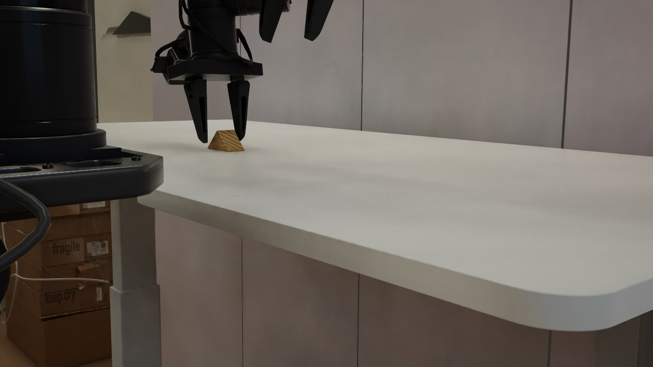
Of the wooden building block seen at (222, 143) and the carton seen at (26, 297), the shallower in depth is the wooden building block.
Of the point at (493, 318) and the point at (521, 244), the shallower in depth is the point at (521, 244).
Of the point at (418, 87) and the point at (535, 66), the shallower in depth is the point at (535, 66).
